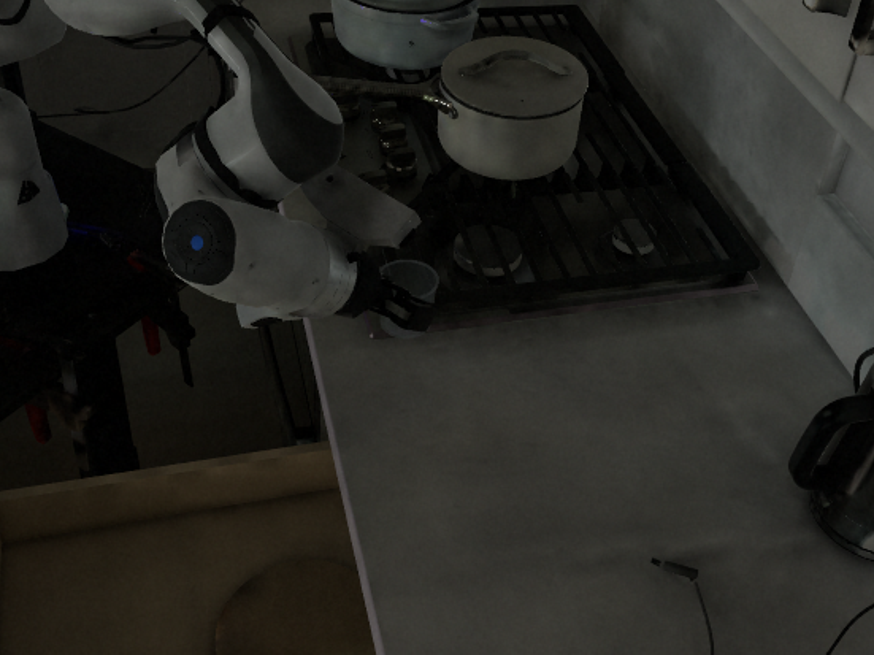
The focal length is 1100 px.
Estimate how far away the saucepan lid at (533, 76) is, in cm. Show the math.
Actual size ≈ 19.9 cm
Edge pixels: (442, 76), (588, 76)
Apparent size = 588 − 442 = 146 px
Depth = focal length × actual size ÷ apparent size = 1100 × 19.9 ÷ 146 = 149.9 cm
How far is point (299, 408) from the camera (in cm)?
166.7
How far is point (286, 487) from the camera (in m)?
1.327
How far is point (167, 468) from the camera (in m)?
1.257
